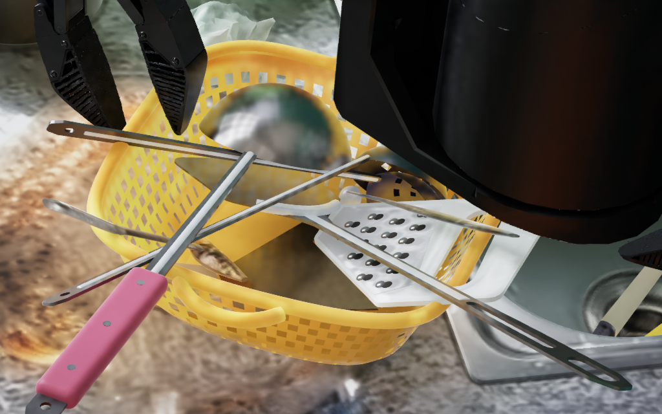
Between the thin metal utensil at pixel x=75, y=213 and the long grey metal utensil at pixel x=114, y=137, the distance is 0.10 m.
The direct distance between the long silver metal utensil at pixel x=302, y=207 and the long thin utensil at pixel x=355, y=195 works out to 0.06 m.
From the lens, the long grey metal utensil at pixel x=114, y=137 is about 1.19 m away.
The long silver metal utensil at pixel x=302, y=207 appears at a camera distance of 1.21 m.
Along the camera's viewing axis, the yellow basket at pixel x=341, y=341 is 1.14 m out.
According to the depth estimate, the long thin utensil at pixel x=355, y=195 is 1.26 m from the camera.
